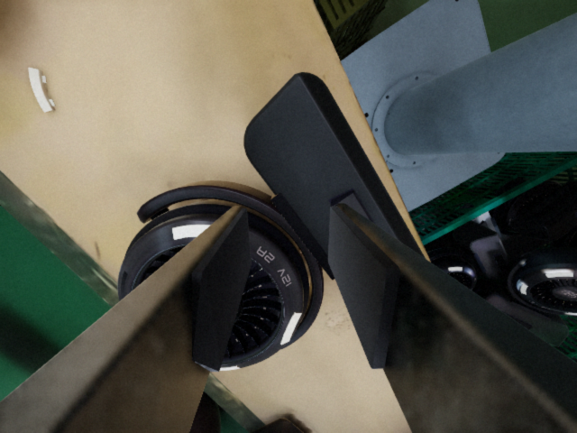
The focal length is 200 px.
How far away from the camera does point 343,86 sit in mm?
211

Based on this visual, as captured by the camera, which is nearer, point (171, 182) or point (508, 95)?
point (171, 182)

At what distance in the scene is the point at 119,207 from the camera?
248 millimetres

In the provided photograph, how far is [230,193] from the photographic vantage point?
6.70 inches

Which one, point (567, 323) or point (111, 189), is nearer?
point (111, 189)

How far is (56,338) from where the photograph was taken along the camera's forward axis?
337 mm

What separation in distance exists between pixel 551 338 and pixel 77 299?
110.7cm

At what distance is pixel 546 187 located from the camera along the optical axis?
59.1cm

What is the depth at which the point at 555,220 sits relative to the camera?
528mm

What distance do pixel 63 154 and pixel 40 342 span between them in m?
0.349

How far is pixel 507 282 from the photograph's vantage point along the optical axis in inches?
22.01

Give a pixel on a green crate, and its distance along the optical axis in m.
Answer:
[482, 204], 0.649 m

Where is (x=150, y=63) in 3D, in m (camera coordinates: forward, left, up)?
(0.203, 0.142, 0.156)

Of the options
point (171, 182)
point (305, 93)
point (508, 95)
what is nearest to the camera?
point (305, 93)

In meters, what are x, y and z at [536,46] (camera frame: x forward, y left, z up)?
(0.242, -0.304, 0.208)

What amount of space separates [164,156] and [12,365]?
0.501 m

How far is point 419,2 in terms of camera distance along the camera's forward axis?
0.782 metres

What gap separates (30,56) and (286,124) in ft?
0.943
